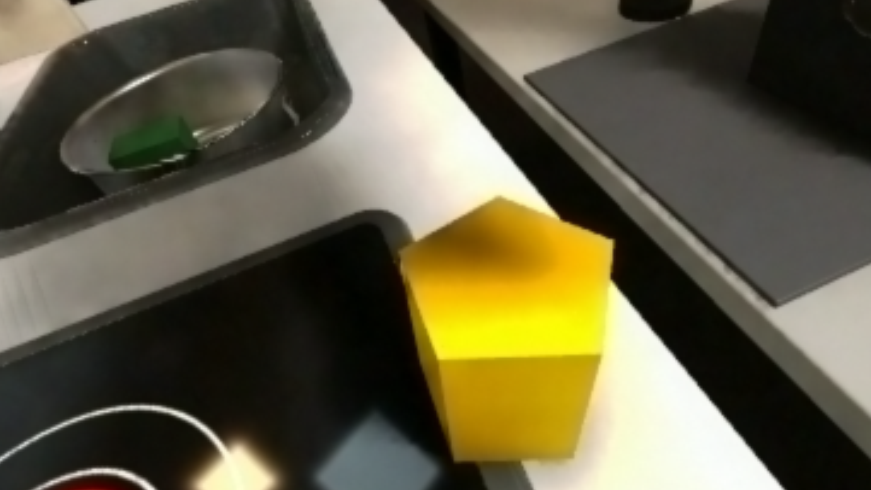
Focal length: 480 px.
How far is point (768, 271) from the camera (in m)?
0.253
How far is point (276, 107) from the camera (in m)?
0.260
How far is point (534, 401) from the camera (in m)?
0.082
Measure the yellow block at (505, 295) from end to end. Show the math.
Physical size ~ 5.2 cm
Edge pixels: (505, 198), (505, 460)
Size in pixels = 460 - 198 = 262 px
